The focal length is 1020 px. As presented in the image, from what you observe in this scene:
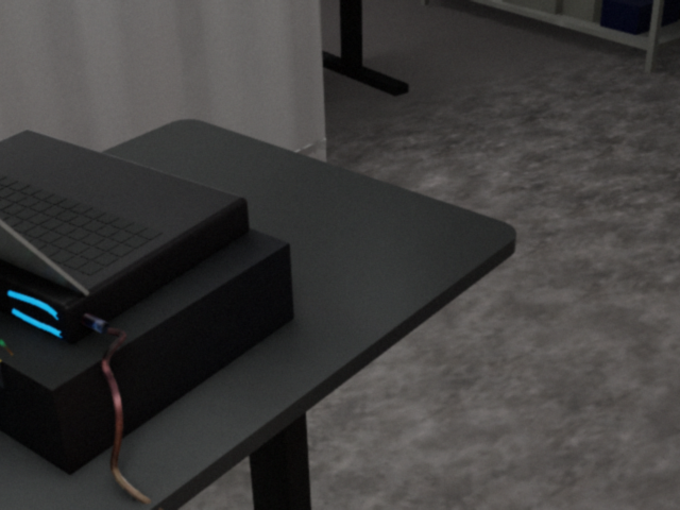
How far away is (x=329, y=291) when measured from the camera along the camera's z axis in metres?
1.123

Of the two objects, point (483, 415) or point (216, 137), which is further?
point (483, 415)

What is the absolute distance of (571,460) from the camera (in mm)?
2167

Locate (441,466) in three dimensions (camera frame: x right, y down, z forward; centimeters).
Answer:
(21.4, 44.7, 215.6)

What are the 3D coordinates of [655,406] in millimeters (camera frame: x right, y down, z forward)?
(713, 343, 2323)

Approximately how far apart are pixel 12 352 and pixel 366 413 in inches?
59.25

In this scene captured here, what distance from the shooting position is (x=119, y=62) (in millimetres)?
2775

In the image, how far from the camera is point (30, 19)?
2582mm

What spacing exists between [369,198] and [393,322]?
0.936 ft

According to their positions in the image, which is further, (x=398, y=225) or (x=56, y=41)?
(x=56, y=41)

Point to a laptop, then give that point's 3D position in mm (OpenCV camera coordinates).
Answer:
(47,216), at (-289, -38, 1005)

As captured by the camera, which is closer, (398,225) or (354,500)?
(398,225)

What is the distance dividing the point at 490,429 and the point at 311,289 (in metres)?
1.240

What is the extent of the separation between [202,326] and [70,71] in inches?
75.97

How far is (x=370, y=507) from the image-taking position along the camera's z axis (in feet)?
6.739

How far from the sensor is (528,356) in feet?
8.213

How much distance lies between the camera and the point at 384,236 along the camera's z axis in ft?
4.022

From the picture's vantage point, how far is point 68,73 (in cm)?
270.8
